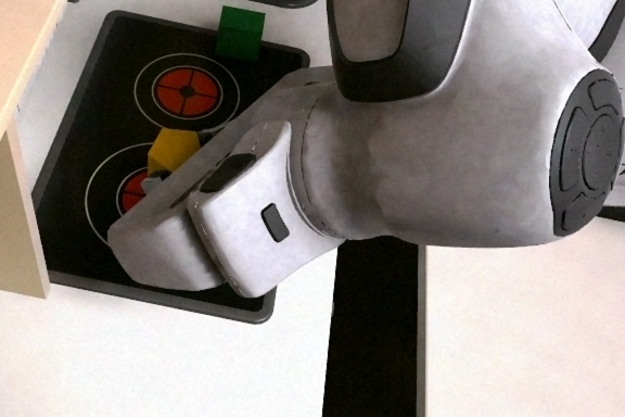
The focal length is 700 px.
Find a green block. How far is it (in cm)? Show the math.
Pixel: (233, 27)
Edges: (235, 58), (244, 9)
Apparent span = sqrt((244 - 235)^2 + (58 - 9)^2) = 50 px
Physical span: about 4.4 cm
Distance = focal length * physical span / apparent span = 700 * 4.4 / 50 = 61.6 cm
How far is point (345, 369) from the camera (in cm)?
105.8
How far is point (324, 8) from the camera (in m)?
0.697
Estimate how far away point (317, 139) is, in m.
0.352
